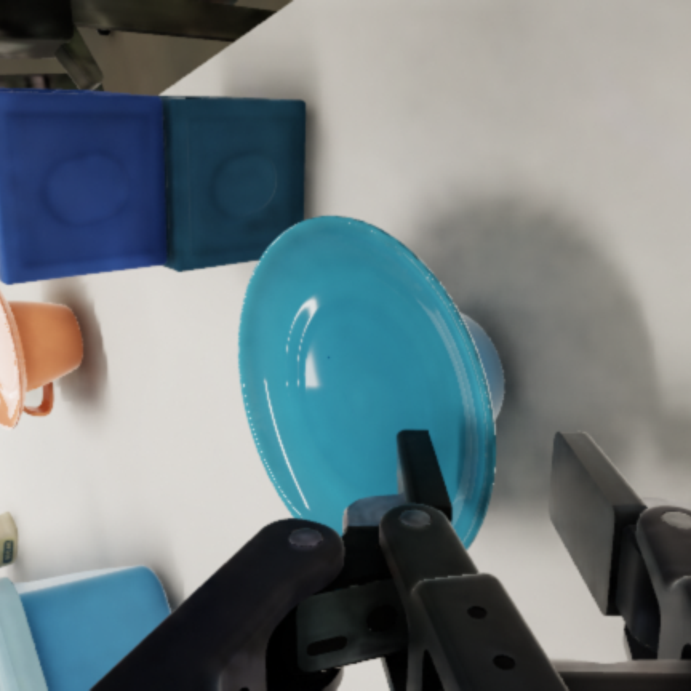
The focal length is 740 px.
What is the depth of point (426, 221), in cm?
22.6
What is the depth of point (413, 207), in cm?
22.9
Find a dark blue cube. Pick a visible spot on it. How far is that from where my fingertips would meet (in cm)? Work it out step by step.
Where the fingertips would meet: pixel (487, 467), depth: about 16.7 cm
Dark blue cube: pixel (232, 181), depth: about 24.7 cm
Ahead = object depth - fingertip depth = 24.7 - 16.7 = 8.0 cm
Right of the fingertips: about -6.6 cm
Down from the fingertips: about -8.2 cm
Total distance = sqrt(ahead^2 + right^2 + down^2) = sqrt(8.0^2 + (-6.6)^2 + (-8.2)^2) = 13.2 cm
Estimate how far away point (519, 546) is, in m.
0.222
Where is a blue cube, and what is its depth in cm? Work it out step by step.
Pixel: (95, 152)
Edges: (47, 89), (52, 279)
Size in pixels = sqrt((52 - 47)^2 + (279 - 89)^2) = 190 px
Actual size: about 5.4 cm
Distance = focal length * actual size / size in pixels = 740 * 5.4 / 190 = 21.0 cm
